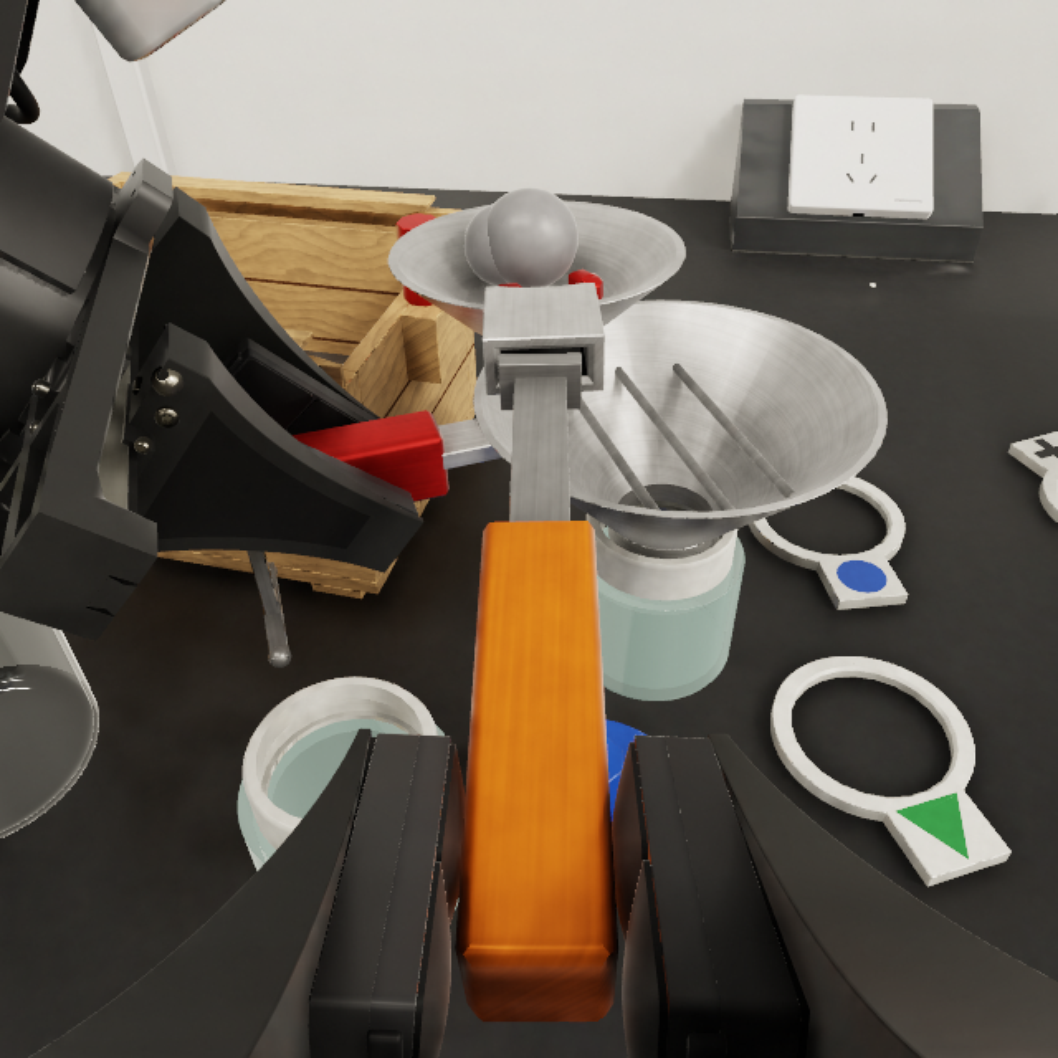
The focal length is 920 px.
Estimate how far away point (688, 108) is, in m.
0.615
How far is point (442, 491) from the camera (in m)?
0.246
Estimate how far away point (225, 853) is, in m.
0.267
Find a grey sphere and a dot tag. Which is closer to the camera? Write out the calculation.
Grey sphere: at (503, 228), depth ≈ 22.6 cm
Dot tag: at (845, 579), depth ≈ 34.3 cm
Depths: 22.6 < 34.3
Answer: grey sphere
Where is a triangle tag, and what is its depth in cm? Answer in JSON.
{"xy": [939, 827], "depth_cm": 26.3}
